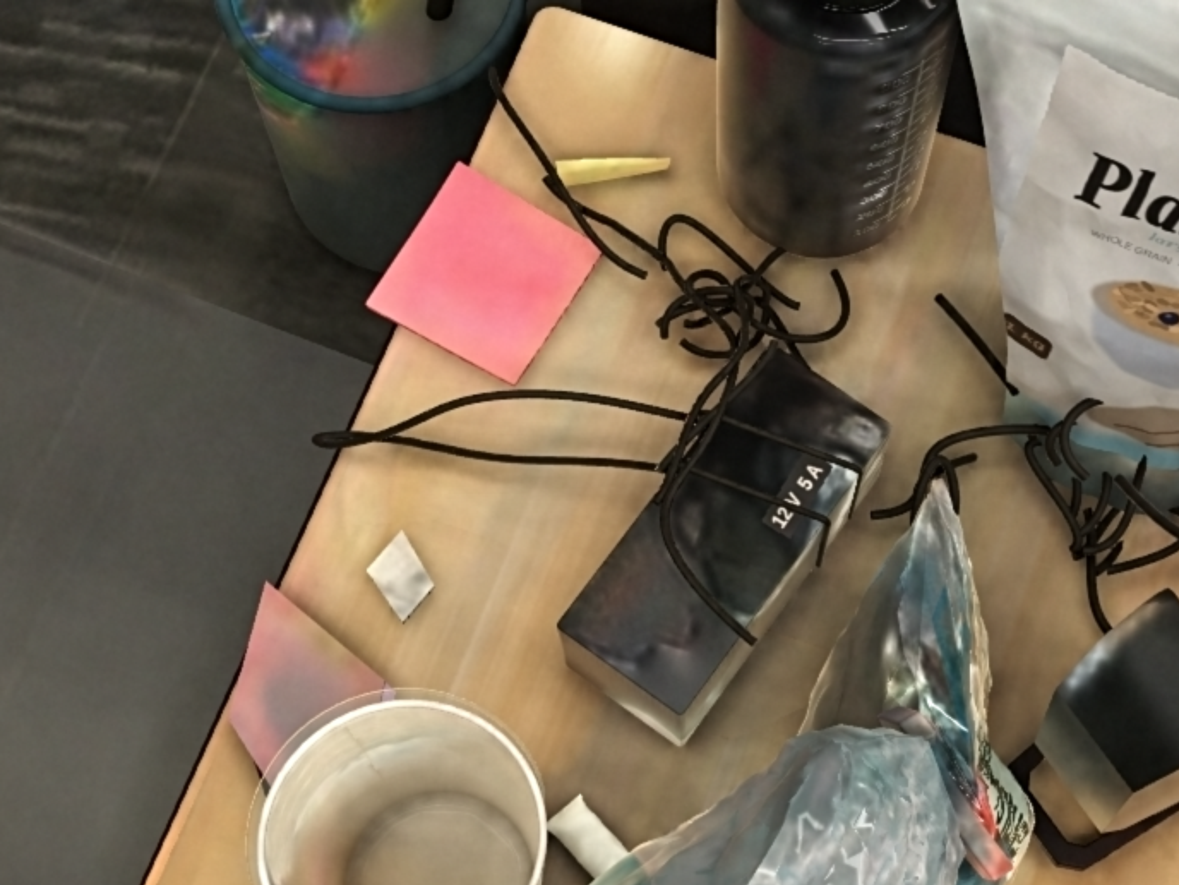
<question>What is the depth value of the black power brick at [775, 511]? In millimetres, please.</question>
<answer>781</answer>
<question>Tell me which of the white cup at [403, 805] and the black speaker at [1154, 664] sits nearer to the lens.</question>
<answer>black speaker</answer>
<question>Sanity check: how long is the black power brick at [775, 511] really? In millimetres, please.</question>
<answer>153</answer>
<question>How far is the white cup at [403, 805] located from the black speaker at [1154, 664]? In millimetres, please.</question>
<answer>313</answer>
